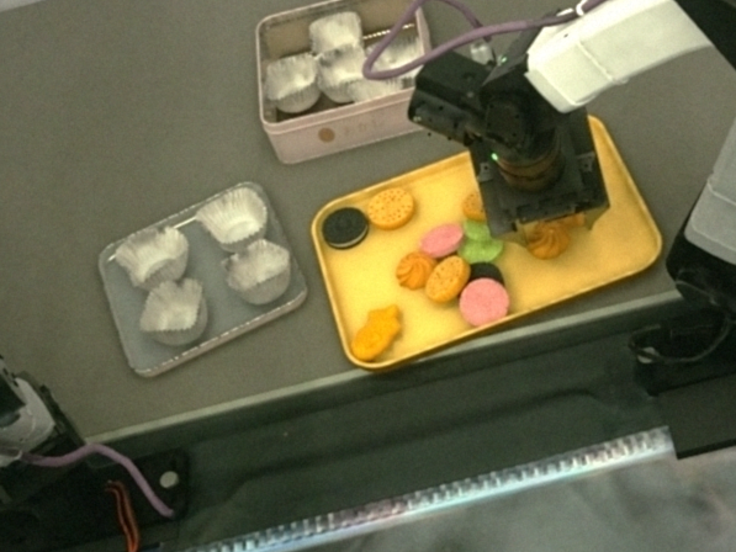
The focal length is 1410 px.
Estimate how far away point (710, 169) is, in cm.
134.4
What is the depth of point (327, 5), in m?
1.556
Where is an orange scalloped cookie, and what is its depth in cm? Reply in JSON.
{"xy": [551, 240], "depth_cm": 130.6}
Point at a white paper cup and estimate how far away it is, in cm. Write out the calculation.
Position in the image: (163, 309)
Edges: (173, 279), (173, 345)
Size in the image = 345 - 279 = 66 px
Actual size: about 6.6 cm
Depth = focal length * actual size / size in the image = 1410 * 6.6 / 66 = 141.0 cm
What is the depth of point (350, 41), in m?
1.584
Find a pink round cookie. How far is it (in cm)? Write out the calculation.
Position in the image: (485, 307)
Edges: (461, 309), (506, 292)
Size in the image = sqrt((506 - 461)^2 + (309 - 292)^2) = 48 px
Actual size: about 4.4 cm
Depth = focal length * actual size / size in the image = 1410 * 4.4 / 48 = 129.3 cm
